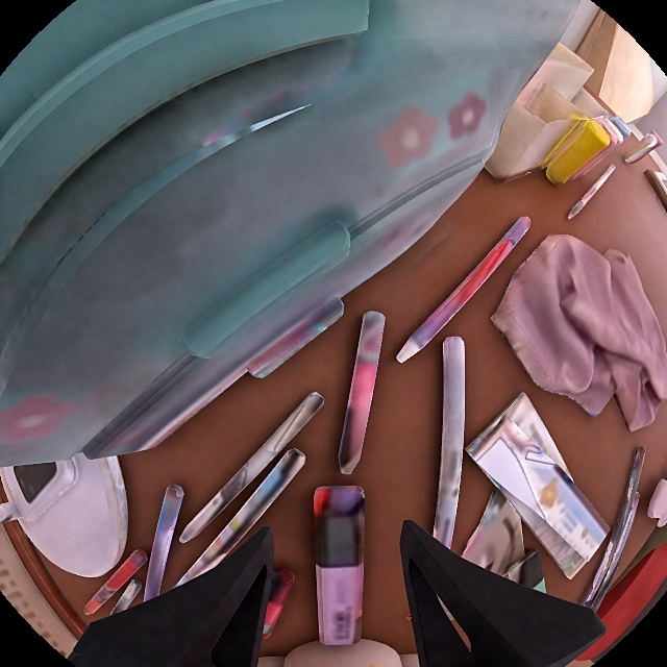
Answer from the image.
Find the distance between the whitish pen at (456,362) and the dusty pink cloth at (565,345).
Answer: 7.7 cm
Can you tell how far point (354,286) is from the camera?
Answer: 14.1 cm
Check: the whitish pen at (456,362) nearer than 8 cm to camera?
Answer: Nope
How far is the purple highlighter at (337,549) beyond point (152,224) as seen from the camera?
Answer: 8.0 cm
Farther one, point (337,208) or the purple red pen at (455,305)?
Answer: The purple red pen at (455,305)
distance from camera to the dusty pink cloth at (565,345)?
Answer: 13.4 cm
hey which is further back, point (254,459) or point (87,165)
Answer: Point (254,459)
